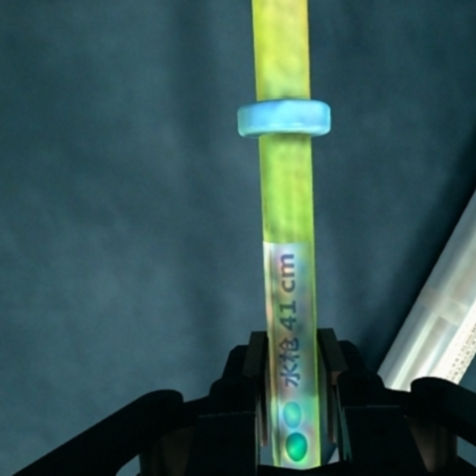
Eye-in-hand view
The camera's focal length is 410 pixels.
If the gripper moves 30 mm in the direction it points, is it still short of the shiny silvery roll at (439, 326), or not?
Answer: Yes.
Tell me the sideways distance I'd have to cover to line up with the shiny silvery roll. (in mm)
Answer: Something like 75 mm to the right.
